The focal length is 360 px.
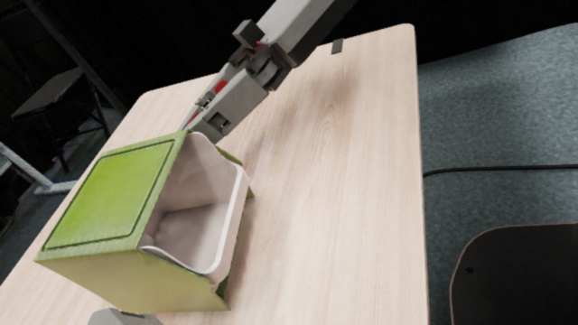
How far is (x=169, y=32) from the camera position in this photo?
1702 millimetres

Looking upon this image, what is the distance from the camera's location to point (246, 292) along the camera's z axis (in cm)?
36.3

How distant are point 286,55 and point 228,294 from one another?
10.25 inches

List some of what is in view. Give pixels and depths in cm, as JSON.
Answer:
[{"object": "green storage box", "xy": [98, 218], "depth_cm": 32.5}]

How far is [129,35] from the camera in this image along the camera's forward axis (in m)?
1.826

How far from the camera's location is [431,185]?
109.0cm

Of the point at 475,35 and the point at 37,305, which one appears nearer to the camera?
the point at 37,305

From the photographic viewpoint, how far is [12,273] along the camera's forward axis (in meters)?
0.547

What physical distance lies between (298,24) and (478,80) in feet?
3.818

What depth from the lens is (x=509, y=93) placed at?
1212 mm

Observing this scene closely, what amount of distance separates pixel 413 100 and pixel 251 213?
0.248 meters

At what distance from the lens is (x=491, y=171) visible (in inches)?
41.05

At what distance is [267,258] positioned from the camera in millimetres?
380

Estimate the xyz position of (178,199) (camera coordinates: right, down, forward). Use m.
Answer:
(-0.141, 0.048, 0.457)

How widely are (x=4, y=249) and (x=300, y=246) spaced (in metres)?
2.069

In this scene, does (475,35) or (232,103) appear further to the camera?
(475,35)

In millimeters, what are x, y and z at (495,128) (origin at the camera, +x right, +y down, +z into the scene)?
(656, -108, 1138)

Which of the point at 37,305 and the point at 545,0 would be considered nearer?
the point at 37,305
